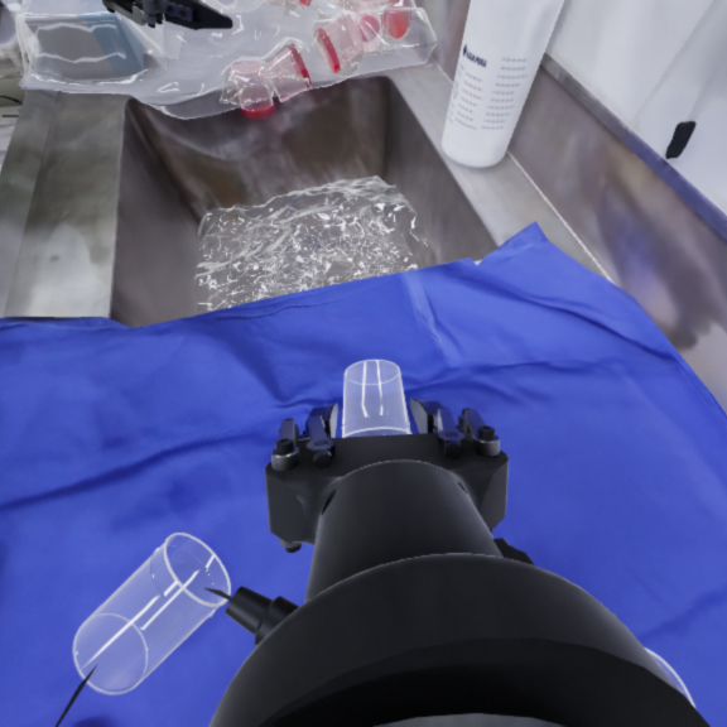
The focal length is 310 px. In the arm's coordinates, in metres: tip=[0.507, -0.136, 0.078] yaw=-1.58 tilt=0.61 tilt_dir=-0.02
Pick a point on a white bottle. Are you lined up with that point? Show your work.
White bottle: pixel (519, 41)
Where the gripper would land, going straight down: (373, 411)
Offset right in the image ≈ 0.155 m
Offset up in the image ≈ 0.320 m
Image right, in the arm's axes = (cos(yaw), sin(yaw)) = (cos(-1.58), sin(-1.58)) = (-0.009, -1.000)
Image up, in the arm's axes = (-sin(yaw), cos(yaw)) = (1.000, -0.009)
Move = offset right × image right + offset up × image up = 0.155 × (-0.009, -1.000) + 0.320 × (1.000, -0.009) = (0.319, -0.158) m
Goal = tip + move = (0.507, -0.136) + (0.319, -0.158) = (0.826, -0.294) m
Length of the move = √(0.319² + (-0.158)²) = 0.356 m
Lined up (within 0.02 m)? 0.356 ≥ 0.02, so no
